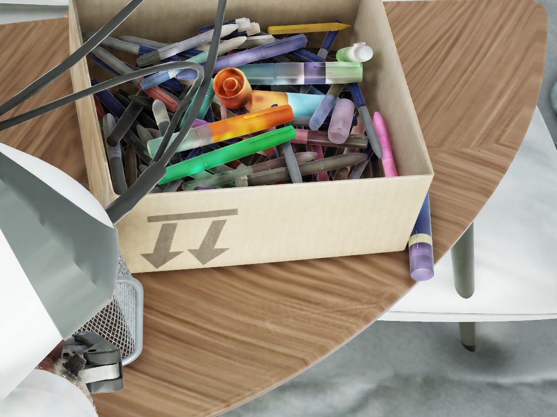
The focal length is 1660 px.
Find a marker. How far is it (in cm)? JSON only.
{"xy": [264, 77], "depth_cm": 127.8}
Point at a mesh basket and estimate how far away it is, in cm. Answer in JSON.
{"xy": [128, 288], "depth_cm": 116.1}
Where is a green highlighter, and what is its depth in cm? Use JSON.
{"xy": [206, 162], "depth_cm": 120.9}
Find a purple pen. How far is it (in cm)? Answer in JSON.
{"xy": [269, 52], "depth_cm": 128.3}
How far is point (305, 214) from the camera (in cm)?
120.1
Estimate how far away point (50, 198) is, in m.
0.809
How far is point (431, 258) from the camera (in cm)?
125.3
